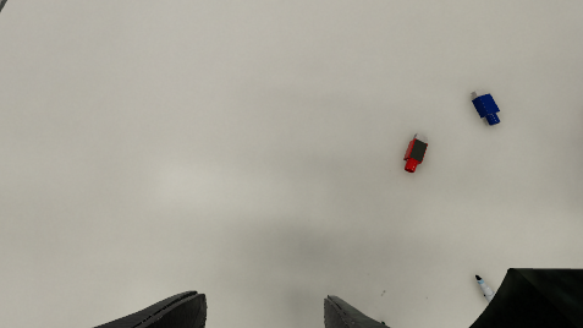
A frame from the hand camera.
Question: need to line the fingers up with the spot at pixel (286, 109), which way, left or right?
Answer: Going by the photo, right.

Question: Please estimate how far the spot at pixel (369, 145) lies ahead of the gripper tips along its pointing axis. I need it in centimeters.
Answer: Looks like 17.2 centimeters.

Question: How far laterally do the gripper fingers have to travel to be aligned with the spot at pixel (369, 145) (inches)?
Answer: It's 3.9 inches right.

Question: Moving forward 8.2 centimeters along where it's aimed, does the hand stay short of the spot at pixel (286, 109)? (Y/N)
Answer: Y

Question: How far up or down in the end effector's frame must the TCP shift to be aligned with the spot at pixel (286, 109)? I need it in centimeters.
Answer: You'd move 2.5 centimeters up.

